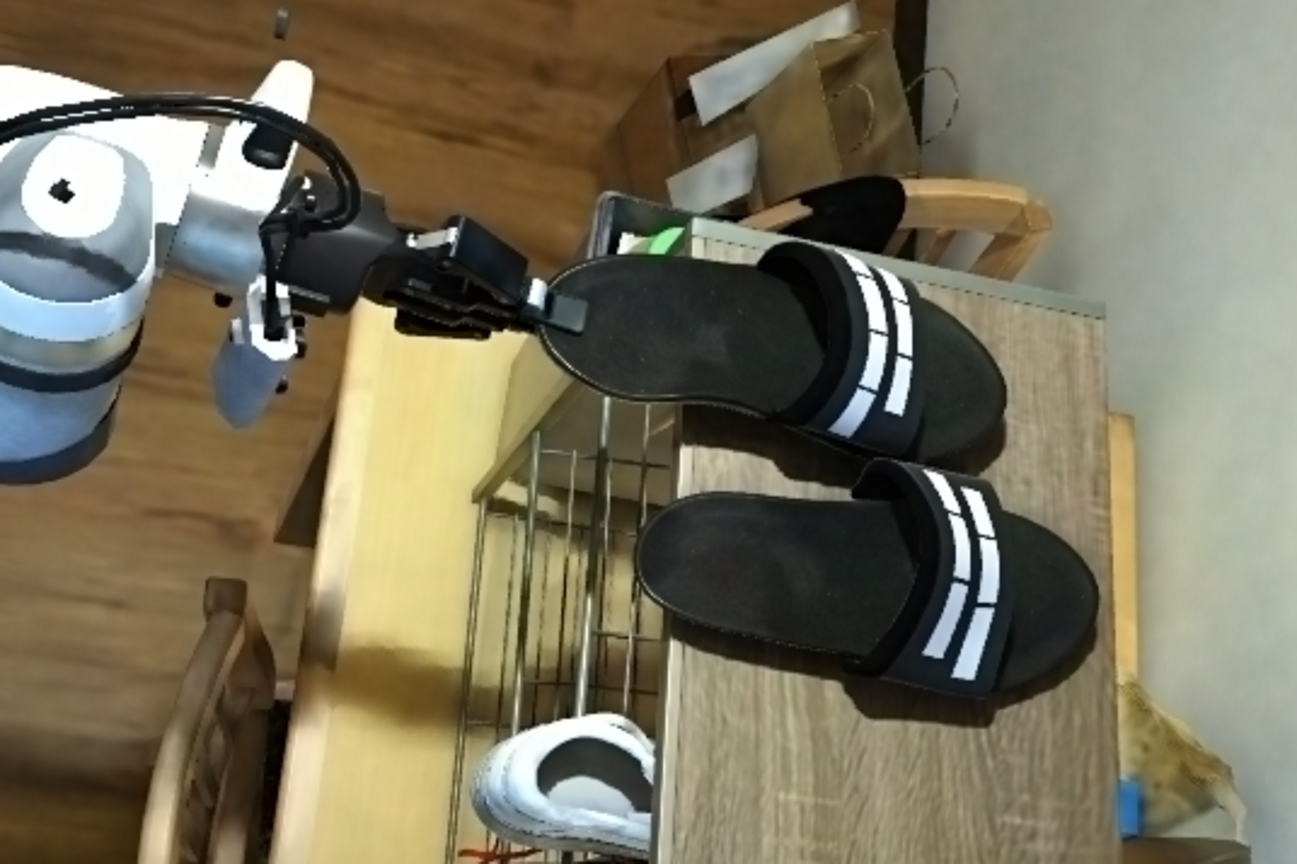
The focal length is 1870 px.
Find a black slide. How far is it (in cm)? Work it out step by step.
Location: (780, 361)
Endpoints: (759, 416), (800, 242)
Size in the image = sqrt((800 - 759)**2 + (416 - 242)**2) = 179 px
Actual size ~ 10.5 cm
Depth = focal length * actual size / size in the image = 1870 * 10.5 / 179 = 109.7 cm
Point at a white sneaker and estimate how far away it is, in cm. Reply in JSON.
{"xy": [557, 768], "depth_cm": 121.5}
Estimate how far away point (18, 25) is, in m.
2.509
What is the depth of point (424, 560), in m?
1.686
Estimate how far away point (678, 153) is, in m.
2.579
